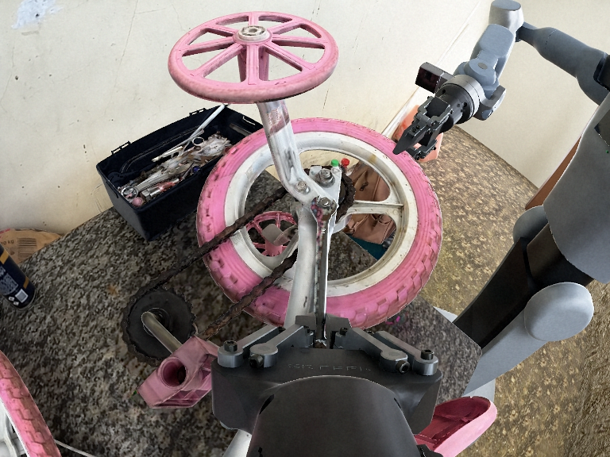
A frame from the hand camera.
Between the silver wrench @ column 320, row 291 and the surface at column 338, row 278, the lens is nearest to the silver wrench @ column 320, row 291.
Along the camera's viewing axis, the surface at column 572, row 430 is 99.9 cm out.
Between the surface at column 101, row 200 and the surface at column 380, row 171, the one lying at greater depth is the surface at column 101, row 200.
